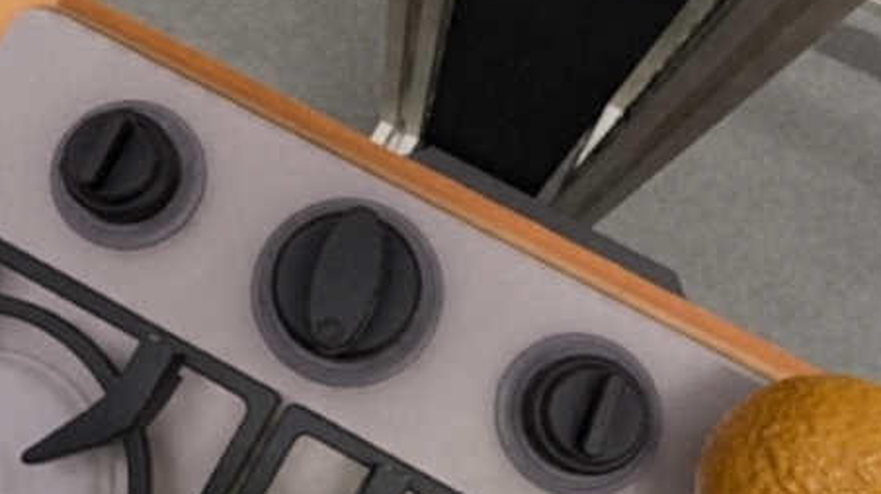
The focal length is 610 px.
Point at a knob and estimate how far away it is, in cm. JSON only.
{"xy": [104, 157], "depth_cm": 18.5}
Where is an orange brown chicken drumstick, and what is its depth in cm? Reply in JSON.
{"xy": [823, 452], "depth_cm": 15.1}
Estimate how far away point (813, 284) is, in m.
0.793
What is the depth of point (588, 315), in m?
0.200
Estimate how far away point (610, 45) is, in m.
0.420
